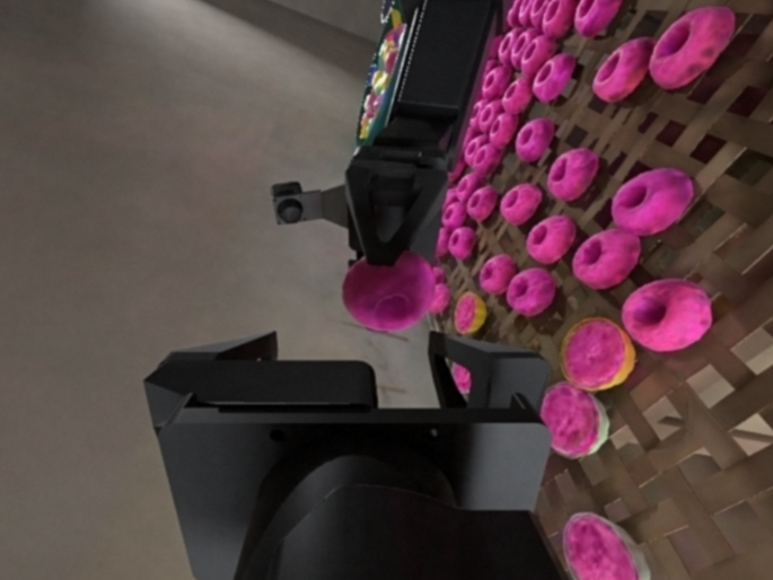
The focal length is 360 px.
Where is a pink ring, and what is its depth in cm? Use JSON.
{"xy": [648, 196], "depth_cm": 30.0}
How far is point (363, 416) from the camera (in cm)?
9.3
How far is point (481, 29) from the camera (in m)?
0.333
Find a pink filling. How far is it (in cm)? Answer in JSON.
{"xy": [614, 579], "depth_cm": 26.3}
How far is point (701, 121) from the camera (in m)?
0.295
